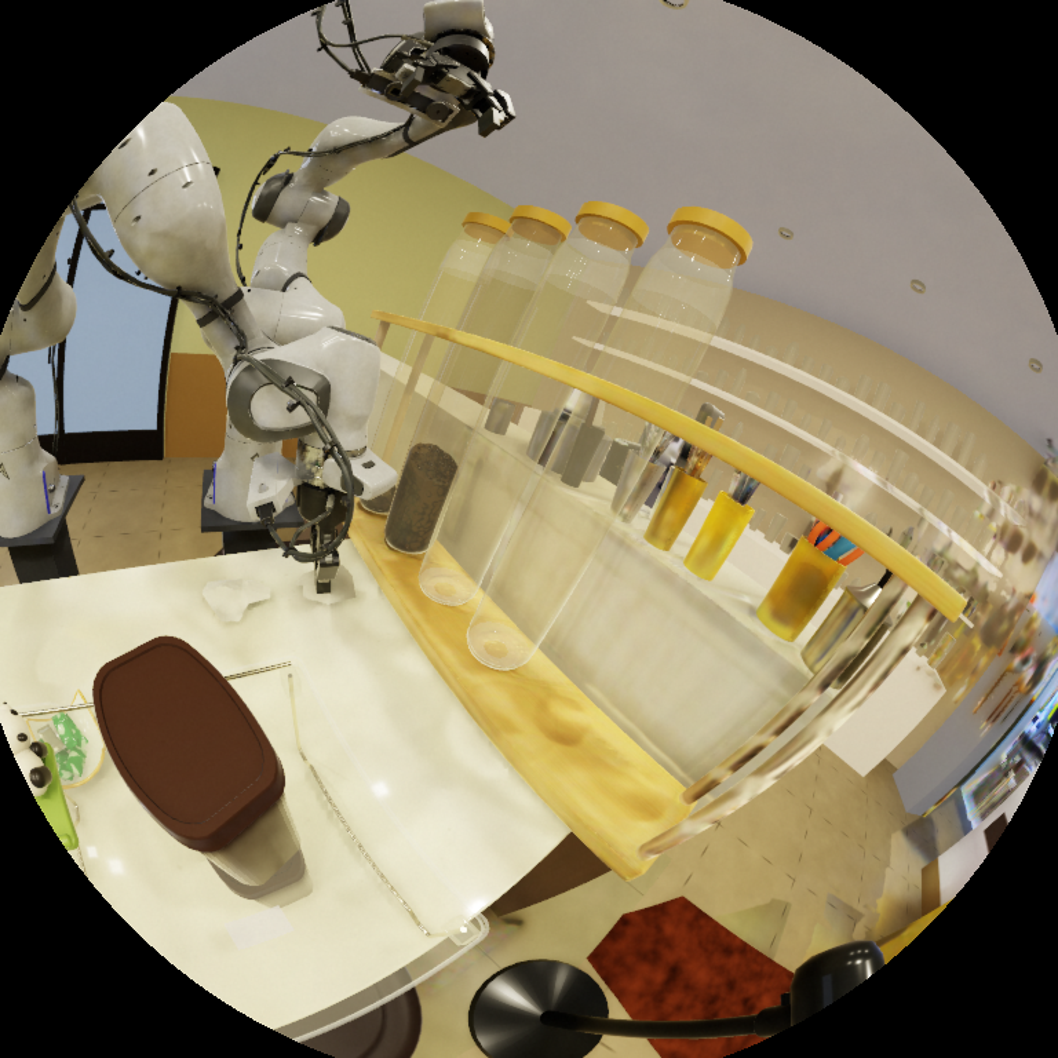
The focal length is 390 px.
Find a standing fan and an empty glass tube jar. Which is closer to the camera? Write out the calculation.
Standing fan: at (550, 967), depth ≈ 64.8 cm
Empty glass tube jar: at (515, 409), depth ≈ 43.1 cm
Compare the depths: 43.1 < 64.8
Closer: empty glass tube jar
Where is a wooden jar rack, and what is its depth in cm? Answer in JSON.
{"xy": [601, 777], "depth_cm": 37.7}
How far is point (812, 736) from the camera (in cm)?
19.9
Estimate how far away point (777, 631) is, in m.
0.396
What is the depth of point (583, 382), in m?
0.321
